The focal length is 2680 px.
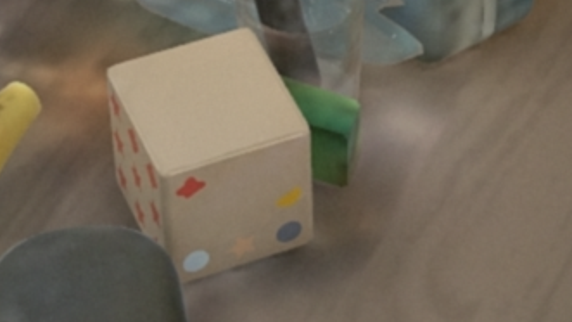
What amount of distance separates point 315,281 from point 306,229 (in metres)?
0.017

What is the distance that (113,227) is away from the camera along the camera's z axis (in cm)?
85.2

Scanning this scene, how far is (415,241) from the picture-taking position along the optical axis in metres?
0.893

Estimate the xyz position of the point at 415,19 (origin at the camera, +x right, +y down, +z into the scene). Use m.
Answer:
(0.046, -0.050, 0.942)

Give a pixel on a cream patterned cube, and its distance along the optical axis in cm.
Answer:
(206,118), 85.7 cm

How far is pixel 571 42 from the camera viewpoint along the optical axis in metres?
0.965

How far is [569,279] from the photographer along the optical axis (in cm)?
88.0

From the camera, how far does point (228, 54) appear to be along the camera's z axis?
87.9 centimetres

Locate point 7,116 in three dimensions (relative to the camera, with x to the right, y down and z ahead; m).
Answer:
(-0.093, -0.015, 0.895)

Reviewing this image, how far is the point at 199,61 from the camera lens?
2.878ft

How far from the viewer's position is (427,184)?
0.913 m

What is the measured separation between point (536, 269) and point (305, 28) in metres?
0.118

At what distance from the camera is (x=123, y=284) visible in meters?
0.832

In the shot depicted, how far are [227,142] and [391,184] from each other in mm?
85
